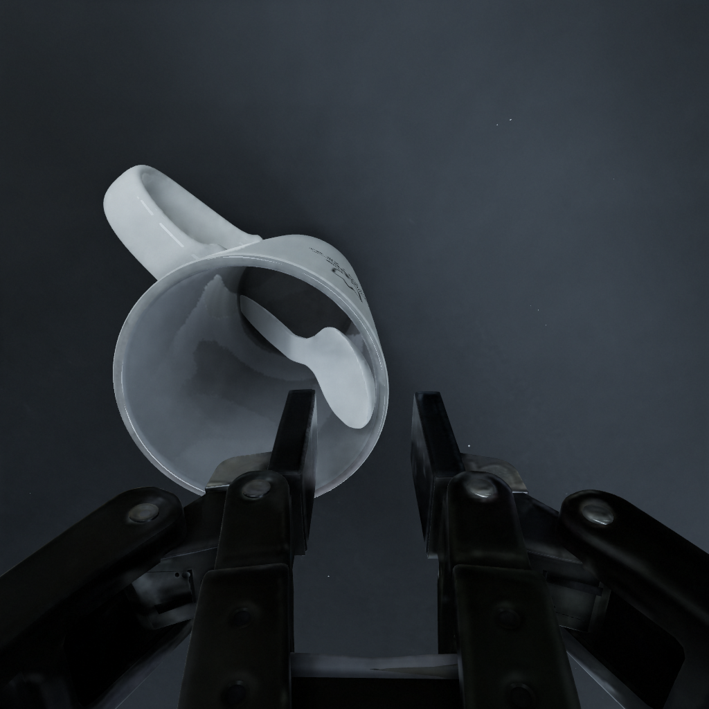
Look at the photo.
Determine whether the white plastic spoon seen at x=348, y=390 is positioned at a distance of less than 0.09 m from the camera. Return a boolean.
False
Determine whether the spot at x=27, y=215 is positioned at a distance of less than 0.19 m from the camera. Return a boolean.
False
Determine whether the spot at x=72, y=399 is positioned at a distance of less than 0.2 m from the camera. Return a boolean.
False
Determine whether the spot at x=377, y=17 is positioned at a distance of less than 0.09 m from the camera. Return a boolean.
False
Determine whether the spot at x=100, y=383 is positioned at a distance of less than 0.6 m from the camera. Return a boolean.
True
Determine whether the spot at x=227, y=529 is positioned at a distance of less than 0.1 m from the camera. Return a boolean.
True
